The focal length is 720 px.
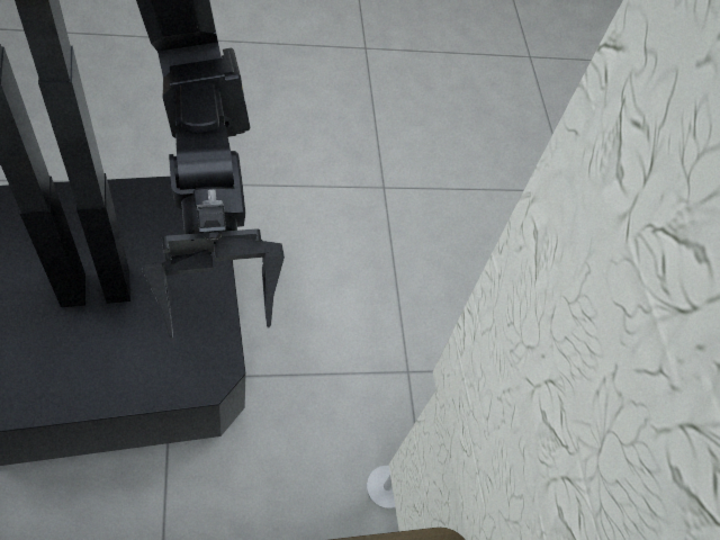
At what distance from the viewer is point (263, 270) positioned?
0.79 meters

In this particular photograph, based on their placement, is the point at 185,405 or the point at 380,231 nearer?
the point at 185,405

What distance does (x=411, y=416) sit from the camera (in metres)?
1.81

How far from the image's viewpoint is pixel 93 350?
59.59 inches

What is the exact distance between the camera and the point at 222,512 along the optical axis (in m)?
1.63

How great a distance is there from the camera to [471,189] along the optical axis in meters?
2.23

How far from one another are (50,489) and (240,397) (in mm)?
467

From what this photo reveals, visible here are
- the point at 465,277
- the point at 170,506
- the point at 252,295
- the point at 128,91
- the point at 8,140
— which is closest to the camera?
the point at 8,140

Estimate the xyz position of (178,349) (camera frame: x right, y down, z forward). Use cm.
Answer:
(-39.0, 17.0, 154.2)

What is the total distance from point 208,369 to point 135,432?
8.31 inches

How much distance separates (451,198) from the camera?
7.203 feet

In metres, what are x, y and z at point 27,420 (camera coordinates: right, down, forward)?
(-0.656, 0.296, 1.420)

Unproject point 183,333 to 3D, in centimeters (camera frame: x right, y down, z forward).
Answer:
(-38.2, 13.8, 156.3)

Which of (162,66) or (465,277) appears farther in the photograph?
(465,277)

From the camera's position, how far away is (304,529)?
163.6cm

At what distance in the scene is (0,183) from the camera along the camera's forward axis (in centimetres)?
198.8

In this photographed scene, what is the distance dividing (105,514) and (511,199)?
1.43m

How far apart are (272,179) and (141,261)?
60.4 cm

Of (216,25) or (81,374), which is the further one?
(216,25)

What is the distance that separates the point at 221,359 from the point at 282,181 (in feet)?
2.45

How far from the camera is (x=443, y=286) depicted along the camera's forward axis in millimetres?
2028

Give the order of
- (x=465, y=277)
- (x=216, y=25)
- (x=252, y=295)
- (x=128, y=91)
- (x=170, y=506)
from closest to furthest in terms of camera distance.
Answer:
(x=170, y=506)
(x=252, y=295)
(x=465, y=277)
(x=128, y=91)
(x=216, y=25)

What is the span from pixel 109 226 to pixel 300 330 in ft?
2.23
